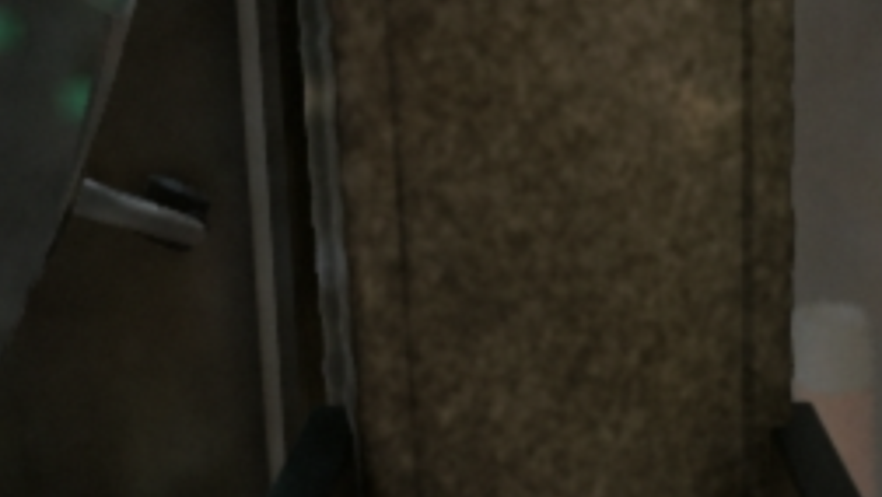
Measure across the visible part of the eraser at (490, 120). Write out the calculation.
True size ≈ 6.1 cm
Opposite edges: (305, 120), (794, 120)
Size in pixels = 794 - 305 = 489 px
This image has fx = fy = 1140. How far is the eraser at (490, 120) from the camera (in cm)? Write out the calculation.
Depth = focal length * true size / size in pixels = 1140 * 6.1 / 489 = 14.2 cm
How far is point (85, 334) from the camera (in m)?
1.057
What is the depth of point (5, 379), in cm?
103.8
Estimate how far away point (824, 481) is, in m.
0.129
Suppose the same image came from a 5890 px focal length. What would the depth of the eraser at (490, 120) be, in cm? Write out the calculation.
Depth = focal length * true size / size in pixels = 5890 * 6.1 / 489 = 73.5 cm
